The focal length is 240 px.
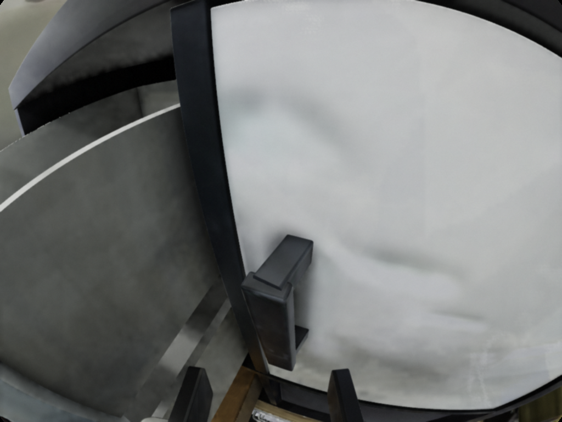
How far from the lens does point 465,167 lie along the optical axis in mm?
53

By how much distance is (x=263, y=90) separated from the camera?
64 millimetres

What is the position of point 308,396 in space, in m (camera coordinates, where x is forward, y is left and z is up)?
(0.349, -0.050, -0.344)

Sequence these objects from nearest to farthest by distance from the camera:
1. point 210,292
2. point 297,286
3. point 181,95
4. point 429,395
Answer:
point 181,95 < point 297,286 < point 429,395 < point 210,292

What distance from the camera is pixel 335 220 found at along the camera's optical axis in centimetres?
8.2

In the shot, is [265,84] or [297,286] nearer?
[265,84]

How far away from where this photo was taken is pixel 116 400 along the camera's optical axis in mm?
75

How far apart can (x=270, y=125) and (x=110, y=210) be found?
0.217 ft

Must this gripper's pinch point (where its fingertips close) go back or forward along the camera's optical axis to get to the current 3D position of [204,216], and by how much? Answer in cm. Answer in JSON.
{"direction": "forward", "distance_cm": 2.0}

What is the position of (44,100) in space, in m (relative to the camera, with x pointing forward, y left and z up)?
(0.193, 0.334, 0.156)

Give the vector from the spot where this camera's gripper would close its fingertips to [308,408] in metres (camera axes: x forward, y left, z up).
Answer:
(0.366, -0.073, -0.417)

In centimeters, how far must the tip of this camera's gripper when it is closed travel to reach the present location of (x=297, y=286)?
4.7

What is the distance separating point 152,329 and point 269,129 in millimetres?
114

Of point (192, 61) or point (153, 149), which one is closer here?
point (192, 61)

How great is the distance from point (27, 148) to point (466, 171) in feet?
1.340

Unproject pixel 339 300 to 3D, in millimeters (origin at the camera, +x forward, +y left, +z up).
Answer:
(108, -28, -43)

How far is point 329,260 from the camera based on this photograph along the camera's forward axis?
0.309 ft

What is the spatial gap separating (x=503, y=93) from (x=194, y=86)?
9.3 cm

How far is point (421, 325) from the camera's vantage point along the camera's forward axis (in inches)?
3.84

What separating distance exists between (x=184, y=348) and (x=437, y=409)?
0.337 metres

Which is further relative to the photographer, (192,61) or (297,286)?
(297,286)

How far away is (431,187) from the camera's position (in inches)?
2.41

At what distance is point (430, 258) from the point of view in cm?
7.5

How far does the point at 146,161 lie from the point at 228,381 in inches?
9.81

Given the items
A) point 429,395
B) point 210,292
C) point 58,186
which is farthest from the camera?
point 210,292

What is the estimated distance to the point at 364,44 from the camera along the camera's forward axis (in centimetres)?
4.7

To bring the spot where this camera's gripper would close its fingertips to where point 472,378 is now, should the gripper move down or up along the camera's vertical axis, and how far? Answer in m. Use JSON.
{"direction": "down", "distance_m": 0.063}
